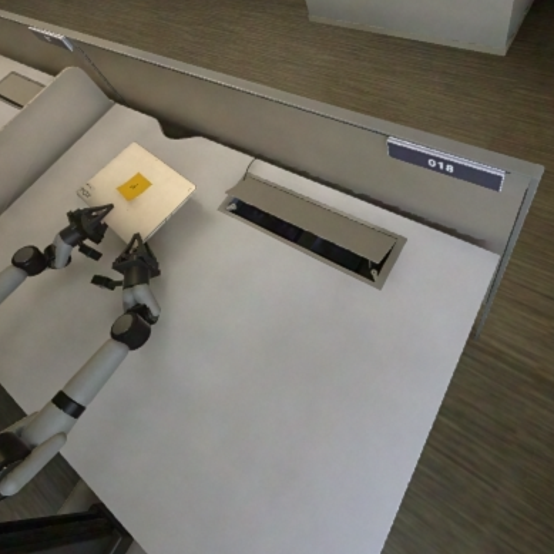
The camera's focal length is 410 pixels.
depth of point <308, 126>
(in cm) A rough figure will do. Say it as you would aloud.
eighty-eight centimetres
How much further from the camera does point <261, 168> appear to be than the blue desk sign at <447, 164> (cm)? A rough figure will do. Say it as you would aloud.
forty-five centimetres
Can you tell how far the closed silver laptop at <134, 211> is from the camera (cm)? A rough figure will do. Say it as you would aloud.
one hundred ten centimetres
